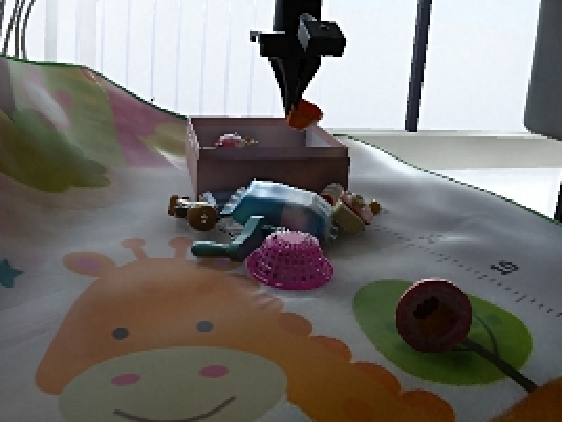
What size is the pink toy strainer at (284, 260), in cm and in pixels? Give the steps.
True span: about 7.7 cm
Edges: (247, 260), (329, 260)
Span in the image = 329 - 247 = 82 px
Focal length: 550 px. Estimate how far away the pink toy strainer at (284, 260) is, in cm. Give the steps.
Distance from the camera = focal length * true span / span in the image = 550 * 7.7 / 82 = 51.6 cm
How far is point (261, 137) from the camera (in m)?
0.866
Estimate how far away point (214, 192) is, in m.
0.665
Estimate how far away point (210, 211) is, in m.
0.569
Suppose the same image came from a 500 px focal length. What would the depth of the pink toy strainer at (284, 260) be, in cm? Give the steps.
Distance from the camera = focal length * true span / span in the image = 500 * 7.7 / 82 = 47.0 cm
